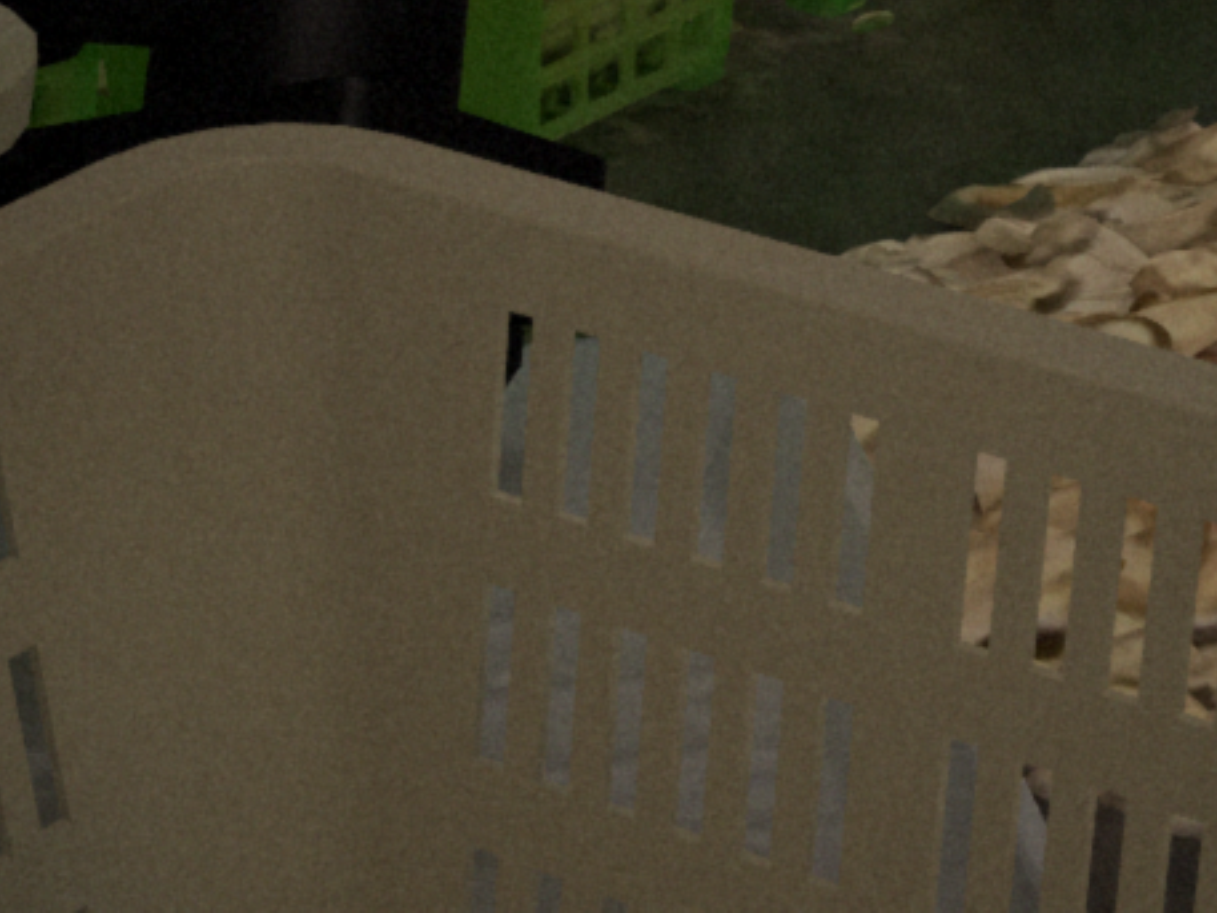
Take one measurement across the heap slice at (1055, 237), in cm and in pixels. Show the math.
Physical span ≈ 1.6 cm
Edge pixels: (1028, 249), (1097, 220)
Apparent span = √((1097 - 1028)² + (249 - 220)²) = 75 px
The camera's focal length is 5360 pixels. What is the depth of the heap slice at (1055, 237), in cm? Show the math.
Depth = focal length · physical span / apparent span = 5360 · 1.6 / 75 = 114.3 cm
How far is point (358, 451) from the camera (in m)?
0.780
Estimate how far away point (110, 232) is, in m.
0.760
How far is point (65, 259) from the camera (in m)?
0.753
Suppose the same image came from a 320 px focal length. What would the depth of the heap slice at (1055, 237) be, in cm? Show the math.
Depth = focal length · physical span / apparent span = 320 · 1.6 / 75 = 6.8 cm
